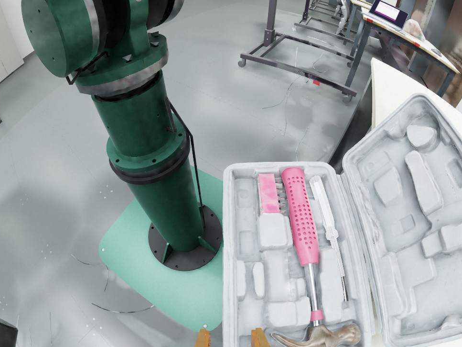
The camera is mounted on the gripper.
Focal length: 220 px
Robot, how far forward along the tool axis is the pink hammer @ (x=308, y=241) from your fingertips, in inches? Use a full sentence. The axial distance from the jaws to the pink hammer @ (x=308, y=241) is 1.4 in.
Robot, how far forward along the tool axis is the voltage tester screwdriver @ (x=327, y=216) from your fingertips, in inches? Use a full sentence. The axial distance from the jaws to the voltage tester screwdriver @ (x=327, y=216) is 2.0 in.
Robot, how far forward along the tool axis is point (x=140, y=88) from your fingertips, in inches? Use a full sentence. The axial distance from the jaws to point (x=140, y=88) is 3.1 in.
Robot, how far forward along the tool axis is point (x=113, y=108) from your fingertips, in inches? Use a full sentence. The axial distance from the jaws to point (x=113, y=108) is 3.0 in.
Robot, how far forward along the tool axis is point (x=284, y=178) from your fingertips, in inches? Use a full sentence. The axial distance from the jaws to point (x=284, y=178) is 3.0 in.
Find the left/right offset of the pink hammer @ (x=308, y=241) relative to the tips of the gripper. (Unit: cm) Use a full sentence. The lateral move that lines the hand up with the pink hammer @ (x=308, y=241) is 6.7 cm right.
